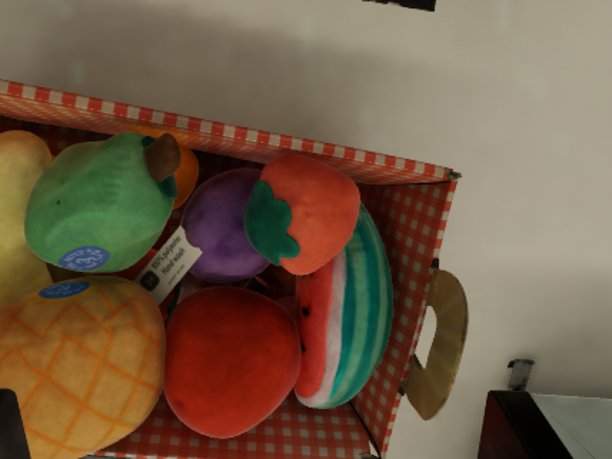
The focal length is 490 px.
Question: distance from camera to the light red plush fruit at (326,202)?
Answer: 0.214 m

Question: If I'm looking through this camera, how far away is the point at (193,418)?
Answer: 0.240 m

Question: Give me the direct distance from the point at (239,322) to the green plush fruit at (92,180).
Answer: 0.098 m

Question: is the point at (475,409) behind the point at (239,322) depth-wise
Answer: Yes

Question: Guess how far the green plush fruit at (92,180) is from the lens.
Answer: 0.199 m

Question: Depth estimate for the point at (325,371), please.
Answer: 0.262 m

Question: Please report the distance between the lens and the point at (263,29).
Answer: 0.304 m

Question: Looking at this photo, what's the depth of the point at (279,202)?
Answer: 0.215 m

